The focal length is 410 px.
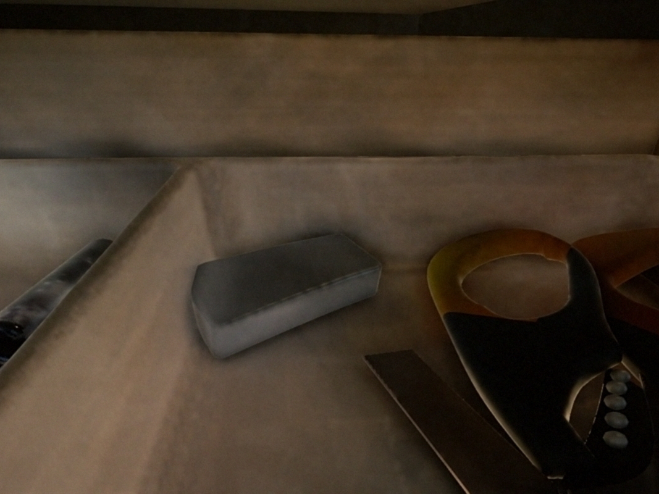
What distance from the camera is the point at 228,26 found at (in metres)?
0.56

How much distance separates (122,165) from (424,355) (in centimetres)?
12.5

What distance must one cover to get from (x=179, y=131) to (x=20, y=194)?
0.203 ft

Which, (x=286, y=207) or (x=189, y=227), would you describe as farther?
(x=286, y=207)

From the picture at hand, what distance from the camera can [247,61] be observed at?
150 millimetres

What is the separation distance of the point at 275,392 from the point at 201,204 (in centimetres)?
7.4

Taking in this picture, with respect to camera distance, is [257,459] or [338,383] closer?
[257,459]

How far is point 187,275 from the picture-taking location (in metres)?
0.12

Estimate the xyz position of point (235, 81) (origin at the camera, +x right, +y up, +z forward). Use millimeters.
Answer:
(-34, 61, 152)

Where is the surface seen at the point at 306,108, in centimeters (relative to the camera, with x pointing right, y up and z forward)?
(-0.9, 5.3, 15.8)

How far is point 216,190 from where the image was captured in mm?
157

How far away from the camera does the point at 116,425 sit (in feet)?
0.25

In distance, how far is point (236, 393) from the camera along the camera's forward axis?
112mm

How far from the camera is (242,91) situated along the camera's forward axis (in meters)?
0.15

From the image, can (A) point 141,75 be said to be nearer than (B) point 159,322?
No

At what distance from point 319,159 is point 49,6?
587mm

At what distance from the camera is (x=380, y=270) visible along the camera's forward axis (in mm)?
147
